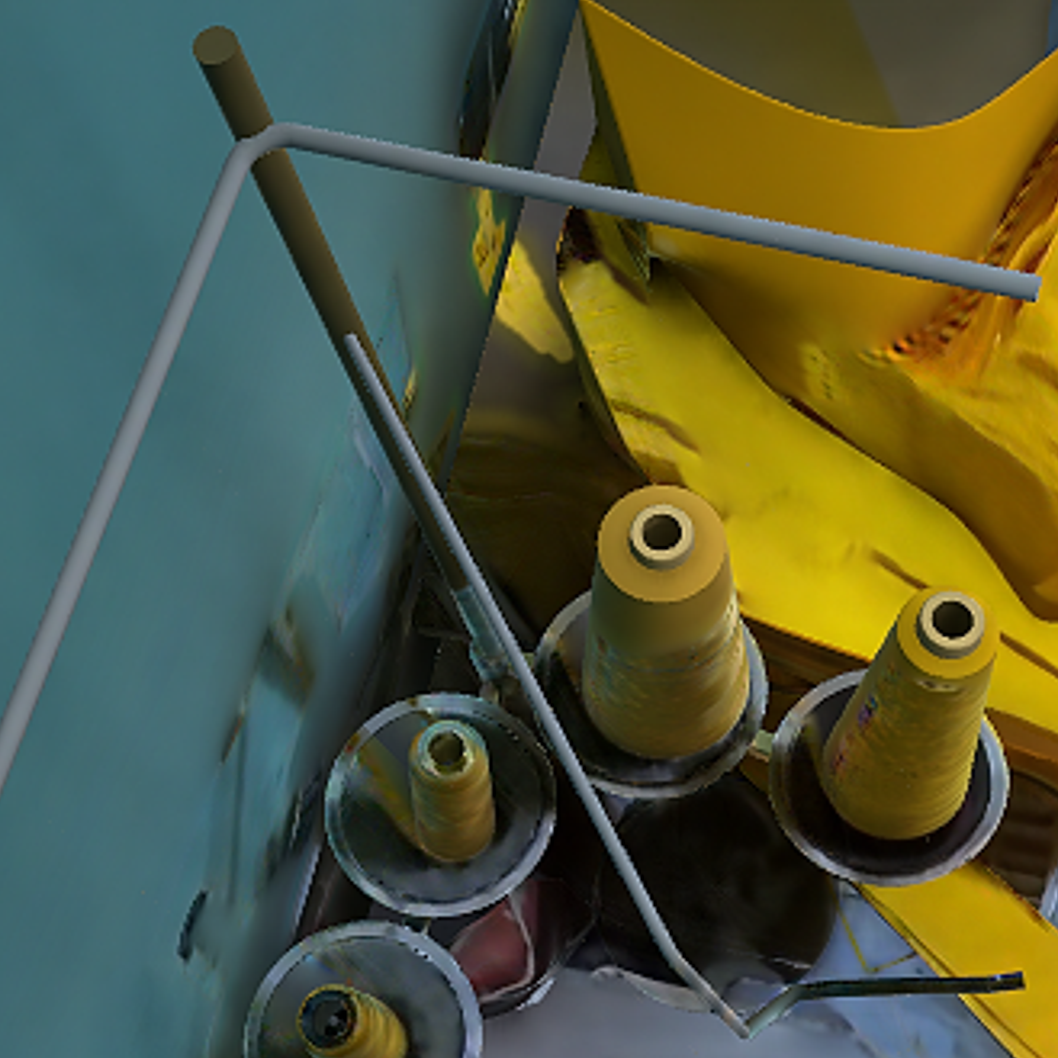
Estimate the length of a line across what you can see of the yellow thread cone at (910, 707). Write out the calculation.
True span ≈ 6.1 cm
Edges: (858, 681), (977, 741)
Span in the image = √((977 - 858)² + (741 - 681)²) = 133 px
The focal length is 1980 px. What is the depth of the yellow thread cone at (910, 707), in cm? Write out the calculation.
Depth = focal length · true span / span in the image = 1980 · 6.1 / 133 = 90.8 cm
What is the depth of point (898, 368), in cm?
103.1
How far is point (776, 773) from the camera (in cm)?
100.3
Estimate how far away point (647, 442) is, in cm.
109.5
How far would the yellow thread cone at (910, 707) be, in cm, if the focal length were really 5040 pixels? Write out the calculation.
Depth = focal length · true span / span in the image = 5040 · 6.1 / 133 = 231.2 cm
